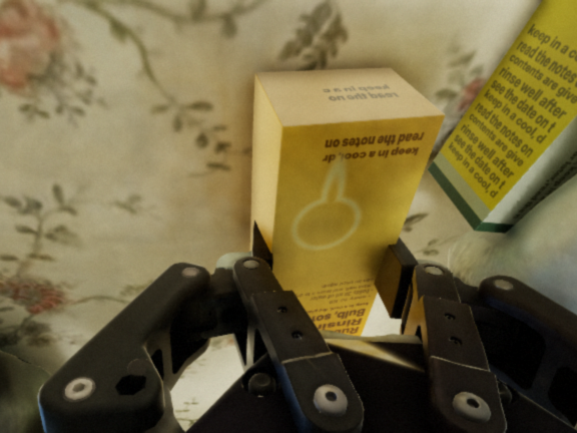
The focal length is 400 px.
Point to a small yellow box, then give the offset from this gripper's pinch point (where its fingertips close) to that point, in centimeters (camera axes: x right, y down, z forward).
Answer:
(315,129), offset (-0.6, -3.4, -6.6)

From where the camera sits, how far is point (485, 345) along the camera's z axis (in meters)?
0.126

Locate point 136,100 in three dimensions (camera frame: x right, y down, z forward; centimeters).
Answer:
(-5.1, -3.9, 13.0)

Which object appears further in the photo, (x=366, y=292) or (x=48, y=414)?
(x=366, y=292)

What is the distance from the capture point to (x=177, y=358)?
11.5 centimetres

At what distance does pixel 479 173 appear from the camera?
0.152 m

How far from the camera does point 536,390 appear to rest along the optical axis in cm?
11.3

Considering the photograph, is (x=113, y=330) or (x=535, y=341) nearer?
(x=113, y=330)

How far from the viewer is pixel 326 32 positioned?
127 millimetres

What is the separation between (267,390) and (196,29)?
0.101 metres

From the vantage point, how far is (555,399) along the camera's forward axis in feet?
0.363

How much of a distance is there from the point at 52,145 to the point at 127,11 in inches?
2.19

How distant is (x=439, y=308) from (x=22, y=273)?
16.4 cm

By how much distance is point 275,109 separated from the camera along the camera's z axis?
0.368 ft

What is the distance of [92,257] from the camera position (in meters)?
0.162

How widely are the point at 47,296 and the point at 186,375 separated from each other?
4.29 inches

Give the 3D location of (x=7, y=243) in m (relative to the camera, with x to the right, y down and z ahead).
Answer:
(-0.112, 0.011, 0.148)
